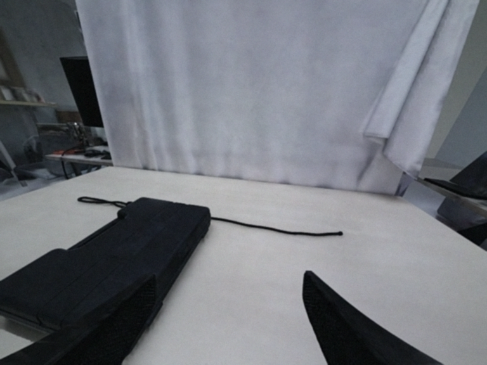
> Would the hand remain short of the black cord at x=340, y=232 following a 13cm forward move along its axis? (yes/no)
Yes
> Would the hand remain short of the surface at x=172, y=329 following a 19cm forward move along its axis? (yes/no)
No
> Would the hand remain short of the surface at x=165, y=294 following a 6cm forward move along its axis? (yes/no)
Yes
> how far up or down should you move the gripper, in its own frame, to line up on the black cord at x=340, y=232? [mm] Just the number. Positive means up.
-103
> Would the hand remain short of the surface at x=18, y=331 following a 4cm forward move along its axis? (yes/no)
Yes
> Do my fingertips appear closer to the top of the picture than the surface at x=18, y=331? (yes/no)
Yes
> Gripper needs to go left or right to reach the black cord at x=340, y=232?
right
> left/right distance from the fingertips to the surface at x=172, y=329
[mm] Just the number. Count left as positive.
93
